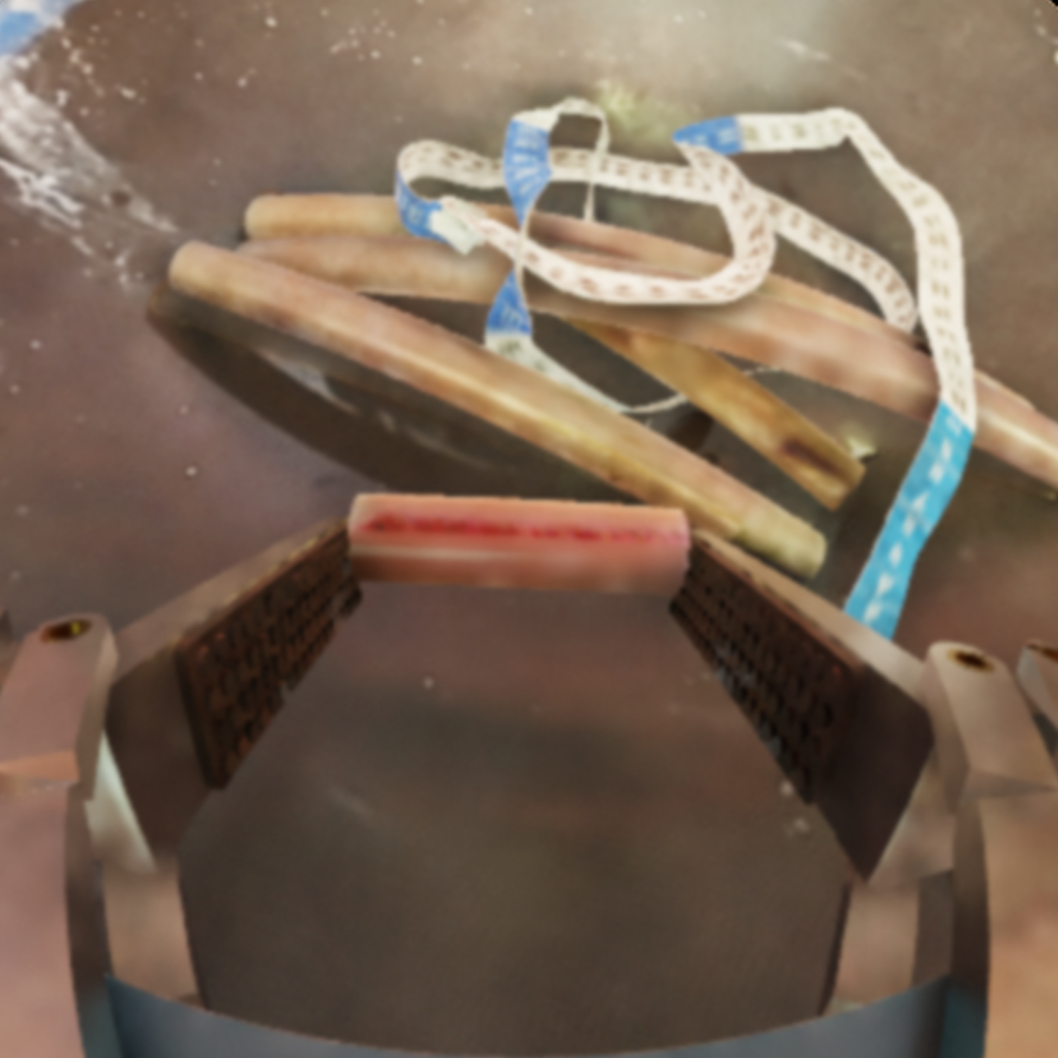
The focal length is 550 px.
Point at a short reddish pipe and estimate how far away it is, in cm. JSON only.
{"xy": [463, 527], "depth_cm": 11.3}
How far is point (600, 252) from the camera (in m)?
0.141
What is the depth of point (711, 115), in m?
0.177
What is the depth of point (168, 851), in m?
0.047
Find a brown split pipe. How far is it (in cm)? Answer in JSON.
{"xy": [767, 419], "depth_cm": 16.6}
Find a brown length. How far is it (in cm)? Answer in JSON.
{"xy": [641, 451], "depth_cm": 14.9}
